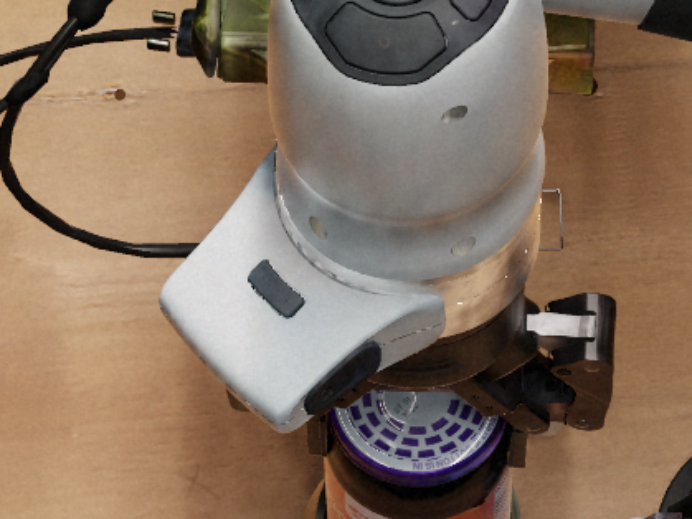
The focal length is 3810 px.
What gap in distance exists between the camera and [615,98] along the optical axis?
5.279 feet

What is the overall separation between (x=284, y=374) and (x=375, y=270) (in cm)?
4.7

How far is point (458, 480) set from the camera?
1.41m

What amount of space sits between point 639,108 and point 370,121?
48.7 centimetres

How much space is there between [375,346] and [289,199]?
56mm

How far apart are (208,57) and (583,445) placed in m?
0.31

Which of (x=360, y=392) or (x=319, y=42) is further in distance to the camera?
(x=360, y=392)

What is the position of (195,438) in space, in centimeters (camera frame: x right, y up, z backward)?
(-6.1, -7.3, -154.9)

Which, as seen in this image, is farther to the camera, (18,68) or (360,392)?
(18,68)

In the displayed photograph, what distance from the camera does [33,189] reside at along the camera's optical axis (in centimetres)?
159.2

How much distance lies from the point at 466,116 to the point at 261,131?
470mm

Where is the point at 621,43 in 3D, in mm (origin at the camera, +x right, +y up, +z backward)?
(117, 91, -1619)

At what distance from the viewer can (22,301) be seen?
1.57 metres

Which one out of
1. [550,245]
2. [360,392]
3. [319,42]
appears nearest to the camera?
[319,42]

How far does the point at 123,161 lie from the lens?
1.60 metres

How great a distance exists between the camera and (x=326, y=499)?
1.51 m

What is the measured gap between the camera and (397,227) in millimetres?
1194

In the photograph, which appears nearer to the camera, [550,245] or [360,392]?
[360,392]

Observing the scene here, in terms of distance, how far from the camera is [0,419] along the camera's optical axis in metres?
1.55

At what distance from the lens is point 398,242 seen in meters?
1.21

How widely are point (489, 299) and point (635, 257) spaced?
338mm

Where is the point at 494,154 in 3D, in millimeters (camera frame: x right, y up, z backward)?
(45, 32, -1165)

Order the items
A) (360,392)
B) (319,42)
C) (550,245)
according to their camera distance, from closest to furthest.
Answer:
(319,42) < (360,392) < (550,245)
